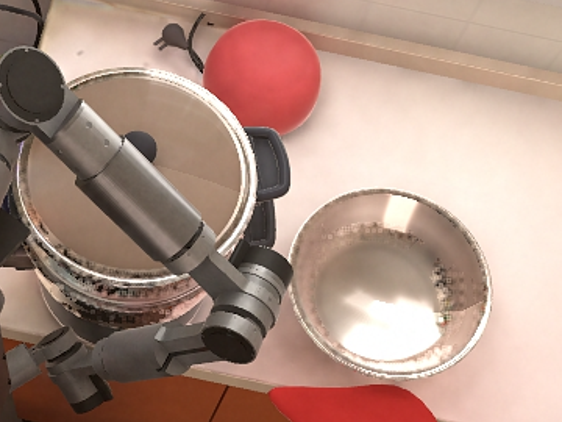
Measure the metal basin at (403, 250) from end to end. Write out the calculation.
Actual size ≈ 29.2 cm
Edge pixels: (315, 209), (463, 357)
Apparent size = sqrt((463 - 315)^2 + (357 - 209)^2) = 209 px
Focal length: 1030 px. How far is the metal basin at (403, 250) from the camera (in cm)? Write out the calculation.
Distance = focal length * actual size / apparent size = 1030 * 29.2 / 209 = 143.9 cm
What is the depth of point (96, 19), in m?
1.669
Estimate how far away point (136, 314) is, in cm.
129.7
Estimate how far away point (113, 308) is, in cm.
125.6
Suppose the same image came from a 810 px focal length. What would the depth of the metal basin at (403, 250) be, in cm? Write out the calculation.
Distance = focal length * actual size / apparent size = 810 * 29.2 / 209 = 113.2 cm
